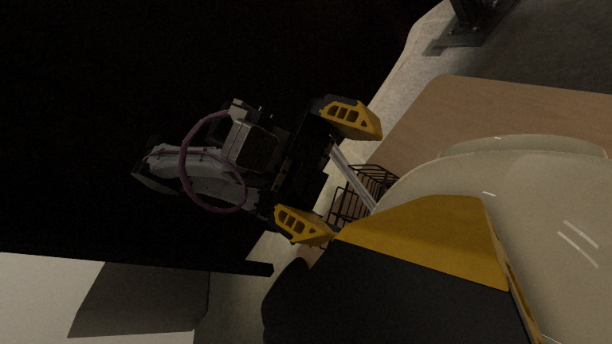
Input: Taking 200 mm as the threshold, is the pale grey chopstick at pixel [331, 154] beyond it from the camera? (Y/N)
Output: Y
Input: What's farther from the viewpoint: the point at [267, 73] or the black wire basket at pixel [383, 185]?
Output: the point at [267, 73]
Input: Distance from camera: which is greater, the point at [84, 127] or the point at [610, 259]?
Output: the point at [84, 127]
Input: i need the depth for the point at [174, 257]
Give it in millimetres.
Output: roughly 1336 mm
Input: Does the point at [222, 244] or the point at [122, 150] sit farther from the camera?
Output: the point at [222, 244]
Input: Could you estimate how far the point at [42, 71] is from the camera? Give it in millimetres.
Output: roughly 705 mm
